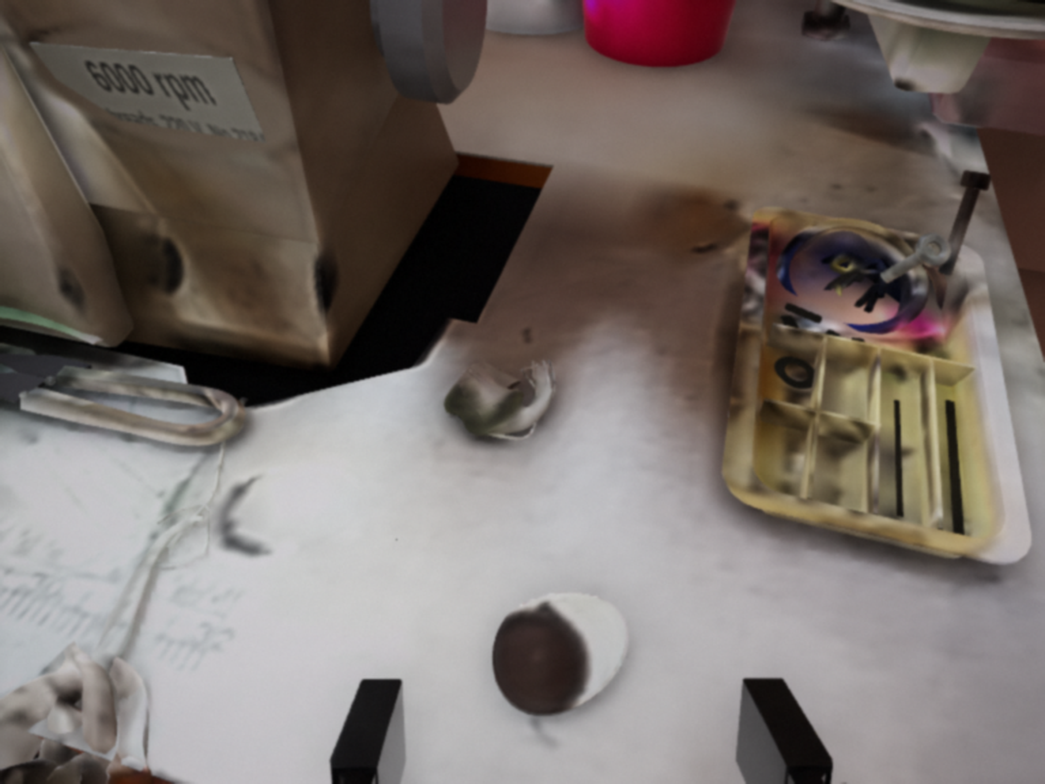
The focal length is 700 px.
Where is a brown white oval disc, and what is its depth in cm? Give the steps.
Pixel: (580, 639)
Endpoints: (492, 654), (625, 654)
Apparent span = 625 - 492 = 133 px
Physical span ≈ 3.3 cm
Depth = focal length · physical span / apparent span = 700 · 3.3 / 133 = 17.4 cm
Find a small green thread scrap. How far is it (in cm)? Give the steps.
Pixel: (478, 411)
Endpoints: (443, 403), (550, 399)
Apparent span = √((550 - 443)² + (403 - 399)²) = 107 px
Physical span ≈ 3.5 cm
Depth = focal length · physical span / apparent span = 700 · 3.5 / 107 = 22.9 cm
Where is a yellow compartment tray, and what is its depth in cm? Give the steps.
Pixel: (832, 437)
Endpoints: (734, 366), (1008, 400)
Apparent span = √((1008 - 734)² + (400 - 366)²) = 276 px
Physical span ≈ 8.2 cm
Depth = focal length · physical span / apparent span = 700 · 8.2 / 276 = 20.8 cm
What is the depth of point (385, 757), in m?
0.112
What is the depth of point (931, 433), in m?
0.209
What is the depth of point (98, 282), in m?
0.230
